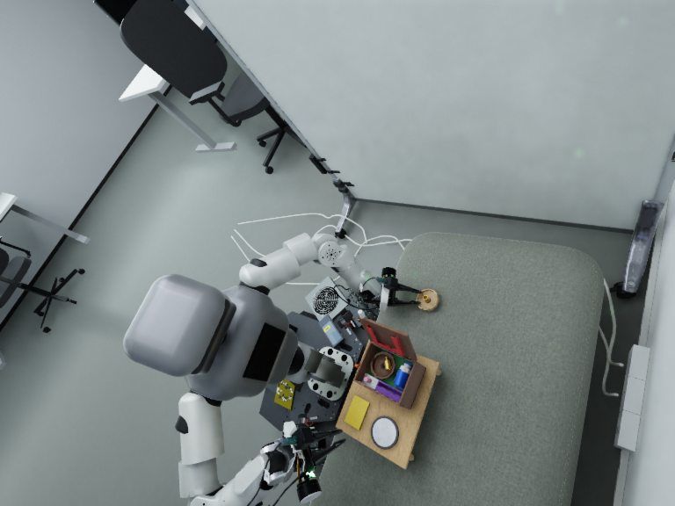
Prompt: What's the depth to the yellow rectangular block @ (359, 410) (metres)? Reply in plain English.
Response: Somewhere near 0.871 meters.

Prompt: I'd like the distance from the camera to the case @ (382, 336). [metres] Reply in plain English.
Response: I'd estimate 0.796 meters.

Prompt: Checking: how far is the case @ (382, 336) from the yellow rectangular block @ (359, 410) (metres)? Reply in plain English.
Response: It's about 0.229 meters.

Prompt: How far from the mirror @ (384, 437) is the dark dish @ (379, 372) (metres)? Reply in plain English.
Response: I'd say 0.148 meters.

Prompt: From the camera, how far is the dark dish @ (379, 372) (metres)? Reply in plain English.
Response: Around 0.862 meters.

